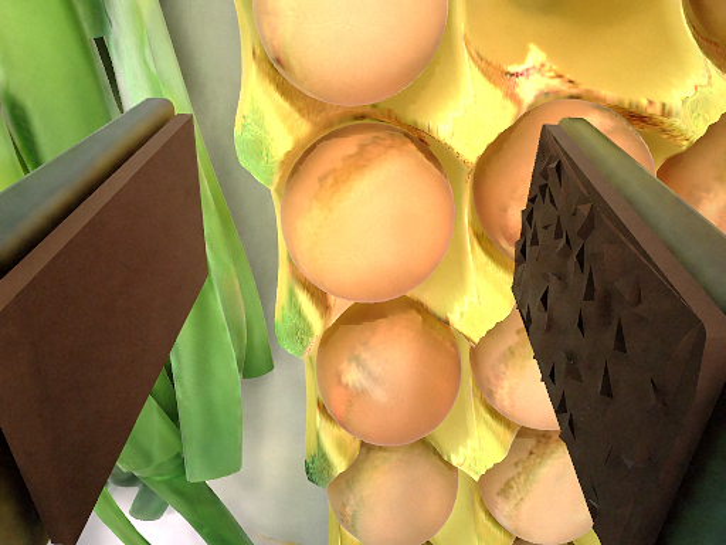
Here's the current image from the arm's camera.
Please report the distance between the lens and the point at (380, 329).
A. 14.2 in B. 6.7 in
B
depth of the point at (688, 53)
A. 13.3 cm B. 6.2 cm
A
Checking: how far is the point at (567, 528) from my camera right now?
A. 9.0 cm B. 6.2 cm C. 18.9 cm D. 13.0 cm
C
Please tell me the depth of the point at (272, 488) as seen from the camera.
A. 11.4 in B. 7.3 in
A
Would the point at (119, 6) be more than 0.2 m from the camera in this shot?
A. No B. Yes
A
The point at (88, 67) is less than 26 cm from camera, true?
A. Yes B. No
A
